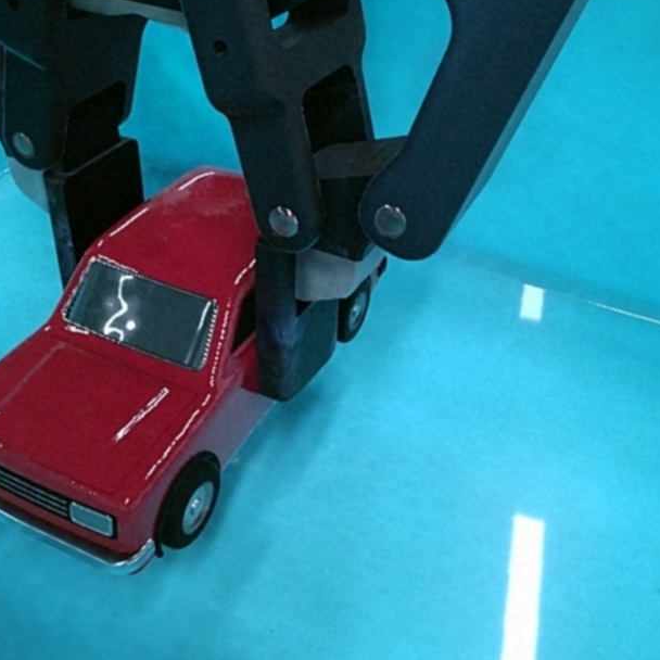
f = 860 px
How much distance separates the camera from the red toy car near [80, 422]? Answer in m.
~0.145 meters
Which is nearer to us in this shot, pixel [278, 482] or pixel [311, 357]?
Pixel [311, 357]
Tell me the distance from the viewpoint to pixel [263, 267]. Answer in m.
~0.151 meters
What depth does the camera see pixel [269, 127] at? Answer in m.
~0.131 meters
Distance of pixel [601, 187] from camera < 0.19 meters?
No
